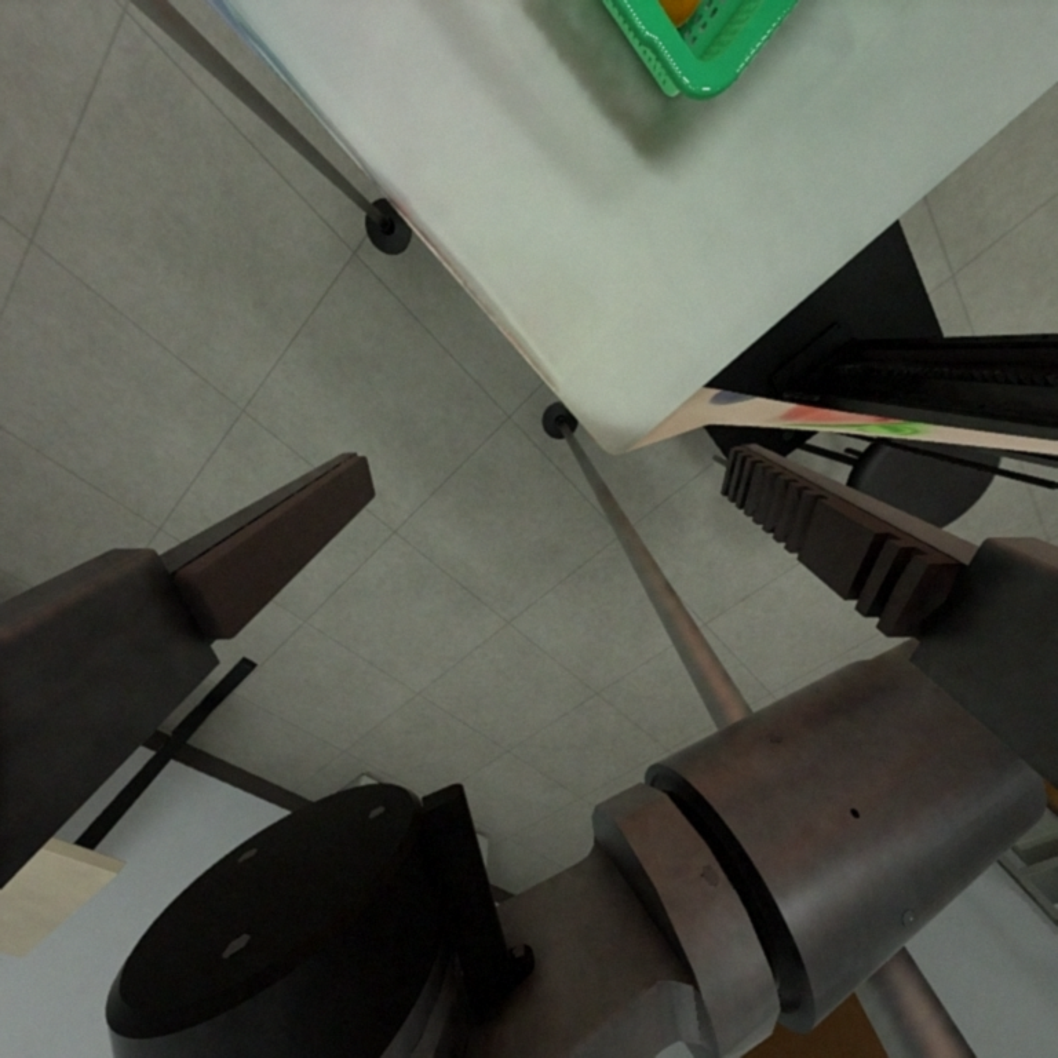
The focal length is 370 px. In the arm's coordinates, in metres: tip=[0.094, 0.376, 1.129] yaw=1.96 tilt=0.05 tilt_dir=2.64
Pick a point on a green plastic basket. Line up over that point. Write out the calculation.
Green plastic basket: at (648, 36)
Where the gripper would land: (522, 362)
Gap right in the picture: about 0.099 m
Gap up in the picture: about 0.238 m
Picture right, in the arm's axes = (cos(yaw), sin(yaw)) = (cos(1.96), sin(1.96)) = (-0.379, 0.925)
Picture up, in the arm's axes = (-sin(yaw), cos(yaw)) = (-0.925, -0.379)
Move = gap right * picture right + gap up * picture up = 0.099 * (-0.379, 0.925) + 0.238 * (-0.925, -0.379) = (-0.258, 0.001) m
New position = tip + move = (0.094, 0.376) + (-0.258, 0.001) = (-0.164, 0.377) m
Distance to move = sqrt((-0.258)^2 + 0.001^2) = 0.258 m
Lined up already (within 0.02 m)? 0.258 >= 0.02, so no
